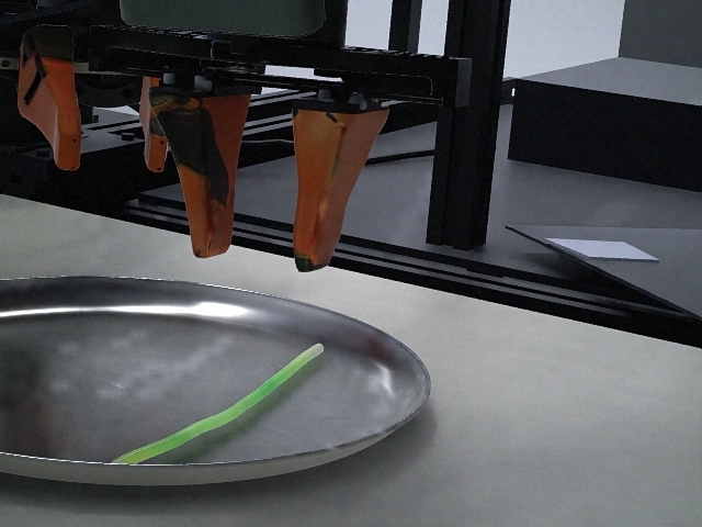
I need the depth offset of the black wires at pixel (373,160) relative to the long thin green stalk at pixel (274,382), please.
0.617 metres
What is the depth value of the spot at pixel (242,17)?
0.606 metres
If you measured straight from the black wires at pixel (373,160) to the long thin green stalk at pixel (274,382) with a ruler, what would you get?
0.634 metres
